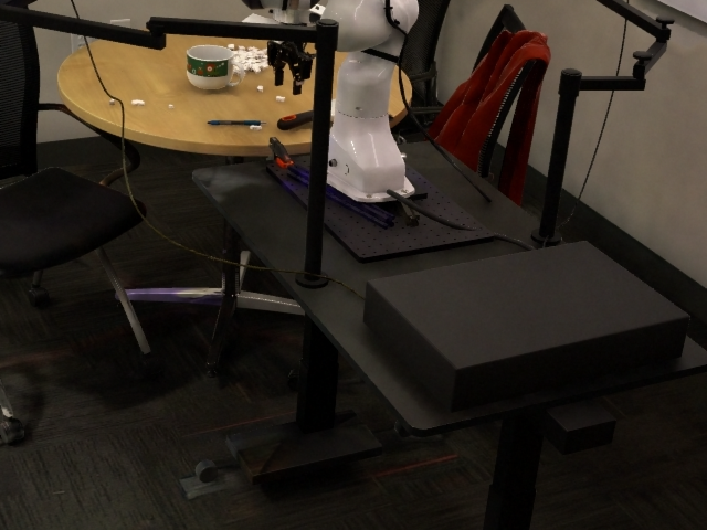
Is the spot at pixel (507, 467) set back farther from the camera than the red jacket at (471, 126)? No.
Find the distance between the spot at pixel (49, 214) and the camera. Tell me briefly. About 10.4 ft from the camera.
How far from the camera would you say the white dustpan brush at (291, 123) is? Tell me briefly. 10.0 ft, roughly.
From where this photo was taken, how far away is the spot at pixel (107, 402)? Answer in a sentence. The spot at pixel (107, 402) sits about 10.7 ft away.
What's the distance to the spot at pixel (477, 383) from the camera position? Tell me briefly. 6.6 ft or so.
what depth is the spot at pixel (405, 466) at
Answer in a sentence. The depth is 10.2 ft.
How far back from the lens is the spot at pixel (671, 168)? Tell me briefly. Estimated at 12.8 ft.
